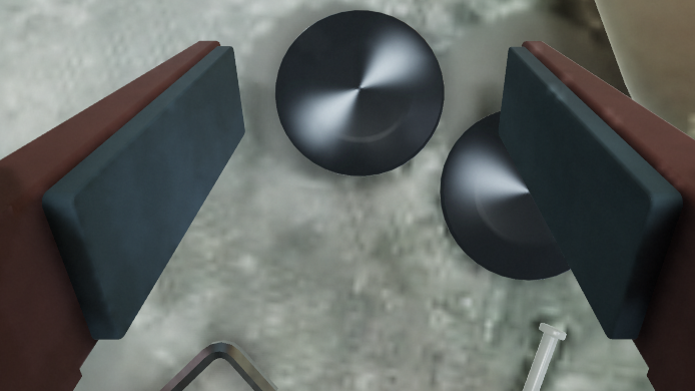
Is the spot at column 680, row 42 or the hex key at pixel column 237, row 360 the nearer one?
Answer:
The spot at column 680, row 42.
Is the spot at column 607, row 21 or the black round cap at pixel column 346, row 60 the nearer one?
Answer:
The spot at column 607, row 21.
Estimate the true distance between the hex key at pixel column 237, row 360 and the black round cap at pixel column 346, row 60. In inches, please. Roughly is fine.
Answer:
approx 3 inches
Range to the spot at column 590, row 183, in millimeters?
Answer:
I'd say 59 millimeters.
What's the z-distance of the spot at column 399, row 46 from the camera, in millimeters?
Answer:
Somewhere near 131 millimeters.
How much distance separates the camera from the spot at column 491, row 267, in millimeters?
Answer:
Approximately 128 millimeters.
